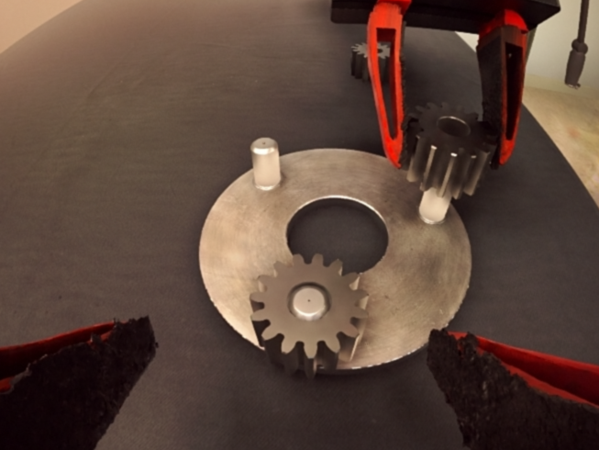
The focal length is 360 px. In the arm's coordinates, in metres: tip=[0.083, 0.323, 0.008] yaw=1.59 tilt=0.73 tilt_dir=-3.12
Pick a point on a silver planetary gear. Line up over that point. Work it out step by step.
Silver planetary gear: pixel (268, 304)
Where the gripper would land: (298, 407)
Error right in the picture ≈ -0.009 m
Error up in the picture ≈ 0.029 m
Picture right, in the arm's axes = (cos(yaw), sin(yaw)) = (cos(1.59), sin(1.59)) = (-0.019, 1.000)
Picture up, in the arm's axes = (-sin(yaw), cos(yaw)) = (-1.000, -0.019)
Move = error right · picture right + error up · picture up = -0.009 · (-0.019, 1.000) + 0.029 · (-1.000, -0.019) = (-0.029, -0.010) m
Target = tip + move = (0.083, 0.323) + (-0.029, -0.010) = (0.054, 0.313) m
Length of the move = √((-0.029)² + (-0.010)²) = 0.031 m
Already lined up (within 0.02 m)? 0.031 ≥ 0.02, so no
